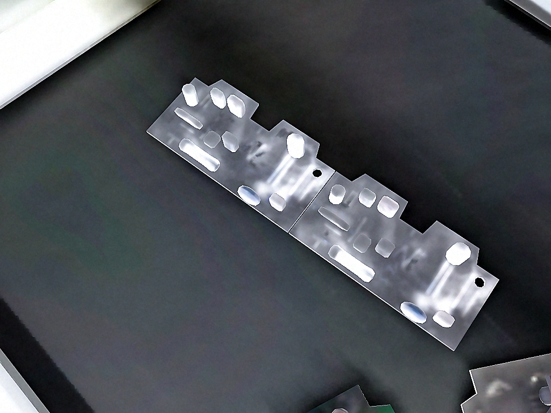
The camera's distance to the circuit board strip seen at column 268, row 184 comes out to 22.2 cm.
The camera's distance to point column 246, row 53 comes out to 24.6 cm.
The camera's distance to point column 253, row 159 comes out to 22.6 cm.
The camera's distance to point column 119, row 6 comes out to 23.8 cm.
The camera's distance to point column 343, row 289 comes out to 20.9 cm.
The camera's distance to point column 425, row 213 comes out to 21.8 cm.
